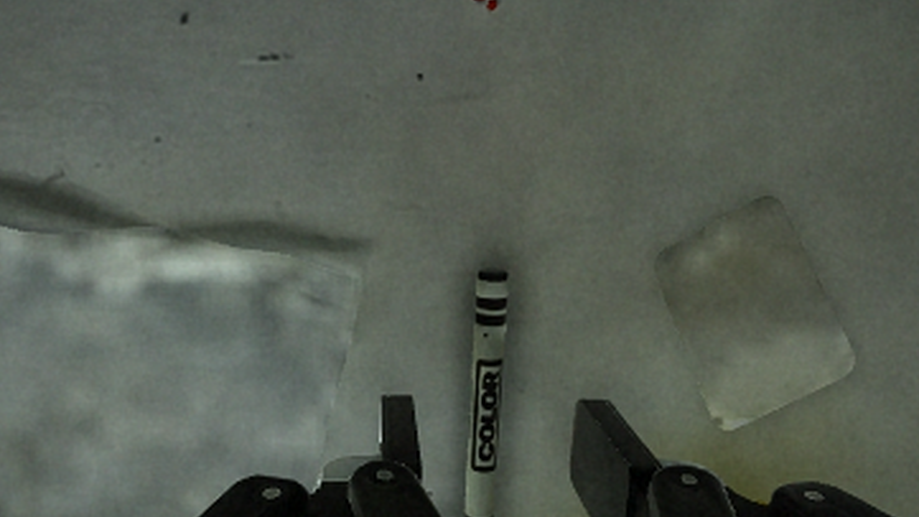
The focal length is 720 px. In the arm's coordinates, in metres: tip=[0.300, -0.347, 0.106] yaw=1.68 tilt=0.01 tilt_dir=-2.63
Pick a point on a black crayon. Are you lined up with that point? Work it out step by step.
Black crayon: at (482, 378)
Where the gripper would land: (479, 409)
Offset right in the image: about 0.000 m
Offset up in the image: about 0.008 m
Image right, in the arm's axes = (cos(yaw), sin(yaw)) = (cos(1.68), sin(1.68)) = (-0.109, 0.994)
Image up, in the arm's axes = (-sin(yaw), cos(yaw)) = (-0.994, -0.109)
Move = offset right * image right + offset up * image up = 0.000 * (-0.109, 0.994) + 0.008 * (-0.994, -0.109) = (-0.008, -0.001) m
New position = tip + move = (0.300, -0.347) + (-0.008, -0.001) = (0.292, -0.348) m
Length of the move = sqrt((-0.008)^2 + (-0.001)^2) = 0.008 m
Lined up (within 0.02 m)? 0.008 < 0.02, so yes
